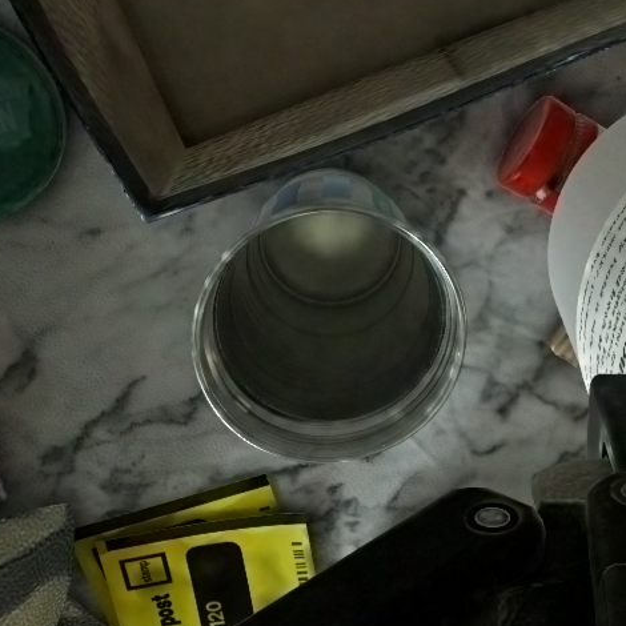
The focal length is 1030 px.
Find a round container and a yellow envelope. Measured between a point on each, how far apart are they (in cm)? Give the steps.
Round container: pixel (322, 381), depth ≈ 41.7 cm
Yellow envelope: pixel (239, 502), depth ≈ 51.3 cm
Gap across the image ≈ 8.9 cm
Depth gap = 51.3 − 41.7 = 9.6 cm
Straight-line distance = √(gap across the image² + depth gap²) = √(8.9² + 9.6²) = 13.1 cm
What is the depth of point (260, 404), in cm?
38.7
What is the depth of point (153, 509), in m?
0.51
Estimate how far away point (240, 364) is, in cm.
39.1
